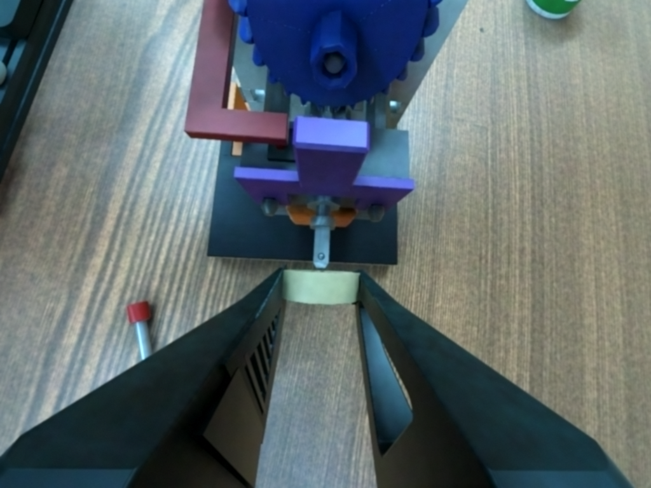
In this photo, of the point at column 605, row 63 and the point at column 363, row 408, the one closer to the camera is the point at column 363, row 408.
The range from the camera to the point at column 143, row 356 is 0.160 meters.
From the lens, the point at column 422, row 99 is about 0.216 meters away.
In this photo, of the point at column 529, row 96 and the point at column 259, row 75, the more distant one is the point at column 529, row 96.
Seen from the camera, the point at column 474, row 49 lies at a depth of 0.228 meters.
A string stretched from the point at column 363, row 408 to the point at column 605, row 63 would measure 0.468 meters.
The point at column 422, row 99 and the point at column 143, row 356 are 0.357 meters apart.
